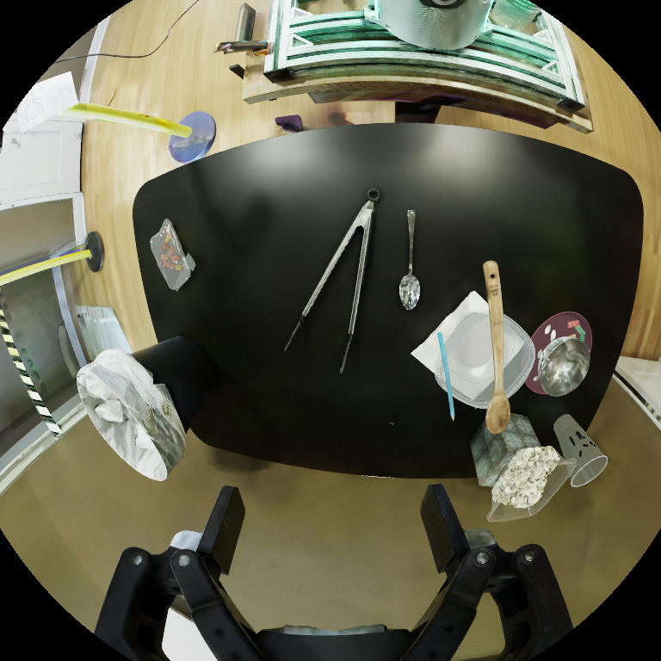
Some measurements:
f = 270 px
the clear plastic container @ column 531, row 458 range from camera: 328 millimeters
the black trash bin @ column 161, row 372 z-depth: 442 millimeters
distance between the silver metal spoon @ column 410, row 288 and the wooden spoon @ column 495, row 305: 152 millimeters
